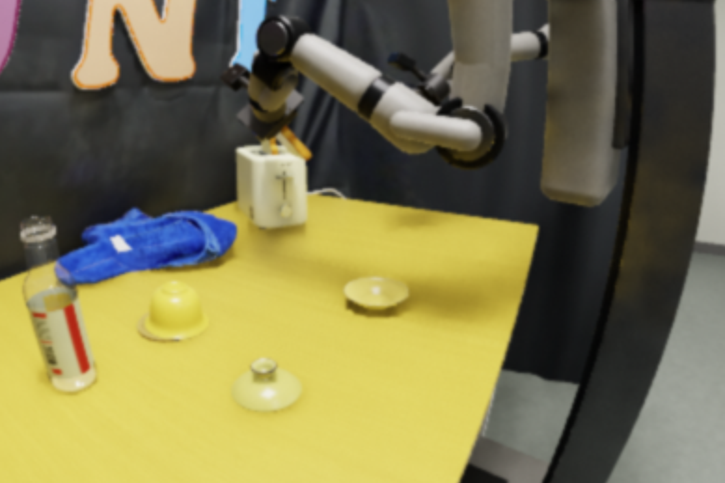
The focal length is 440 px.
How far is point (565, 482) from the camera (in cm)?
59.1
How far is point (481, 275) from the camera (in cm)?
73.3
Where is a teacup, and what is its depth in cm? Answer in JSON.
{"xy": [164, 317], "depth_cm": 51.4}
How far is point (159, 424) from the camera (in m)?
0.365
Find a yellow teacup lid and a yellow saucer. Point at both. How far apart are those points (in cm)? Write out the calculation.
Yellow teacup lid: pixel (263, 377), depth ≈ 42.0 cm
Yellow saucer: pixel (373, 299), depth ≈ 64.1 cm
Gap in the image plane ≈ 13.1 cm
Depth gap = 64.1 - 42.0 = 22.1 cm
Total distance = √(gap in the image plane² + depth gap²) = √(13.1² + 22.1²) = 25.7 cm
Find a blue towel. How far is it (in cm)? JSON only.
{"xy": [209, 239], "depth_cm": 74.8}
